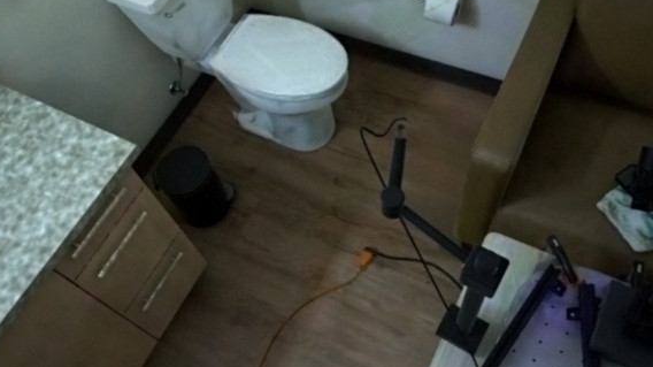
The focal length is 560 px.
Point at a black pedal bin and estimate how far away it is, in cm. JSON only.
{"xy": [187, 186], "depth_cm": 200.3}
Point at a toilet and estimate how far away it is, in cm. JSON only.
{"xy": [298, 65], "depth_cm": 198.9}
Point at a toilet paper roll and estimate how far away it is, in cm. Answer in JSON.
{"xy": [443, 5], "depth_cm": 192.3}
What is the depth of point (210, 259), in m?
2.155
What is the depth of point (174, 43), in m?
1.984
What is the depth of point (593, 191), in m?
1.530
